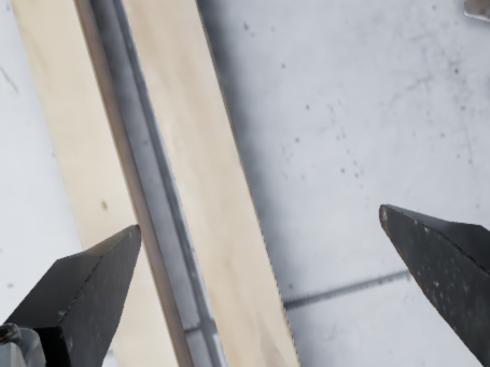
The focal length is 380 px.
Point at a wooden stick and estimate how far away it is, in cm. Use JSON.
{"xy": [263, 346], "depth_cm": 17.3}
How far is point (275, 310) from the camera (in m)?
0.172
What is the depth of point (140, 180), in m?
0.197
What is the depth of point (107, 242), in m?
0.105
